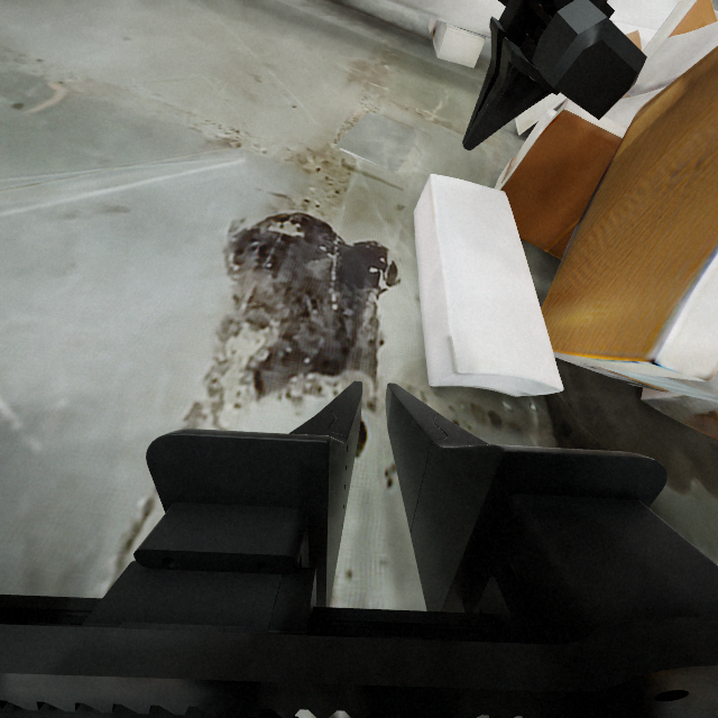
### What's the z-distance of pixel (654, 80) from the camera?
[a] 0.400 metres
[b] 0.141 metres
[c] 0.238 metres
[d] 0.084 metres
[c]

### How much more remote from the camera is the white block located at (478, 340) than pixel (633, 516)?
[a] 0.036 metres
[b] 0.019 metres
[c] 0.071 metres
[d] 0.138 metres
[d]

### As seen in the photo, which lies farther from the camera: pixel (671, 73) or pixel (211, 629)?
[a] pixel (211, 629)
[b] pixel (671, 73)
[b]

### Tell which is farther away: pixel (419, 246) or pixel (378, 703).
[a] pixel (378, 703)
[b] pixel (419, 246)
[b]

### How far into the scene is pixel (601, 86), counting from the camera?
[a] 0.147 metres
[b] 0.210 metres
[a]

